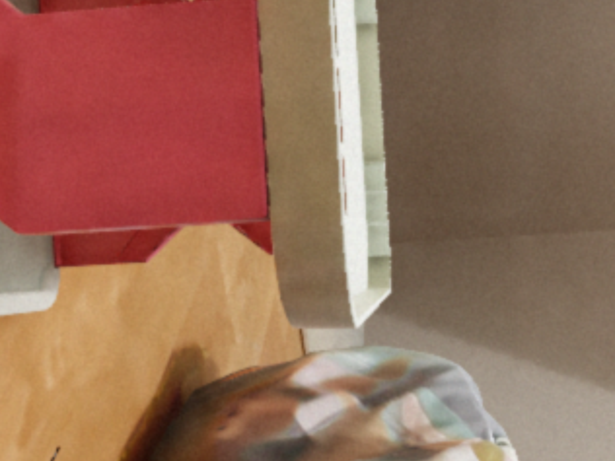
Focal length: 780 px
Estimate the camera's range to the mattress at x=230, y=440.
Roughly 53.9 centimeters.

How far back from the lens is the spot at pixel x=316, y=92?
Roughly 14.4 centimeters from the viewpoint.

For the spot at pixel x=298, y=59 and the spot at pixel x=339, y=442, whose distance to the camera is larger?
The spot at pixel x=339, y=442 is farther.

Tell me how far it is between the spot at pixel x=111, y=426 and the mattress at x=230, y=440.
Approximately 8.0 centimeters.

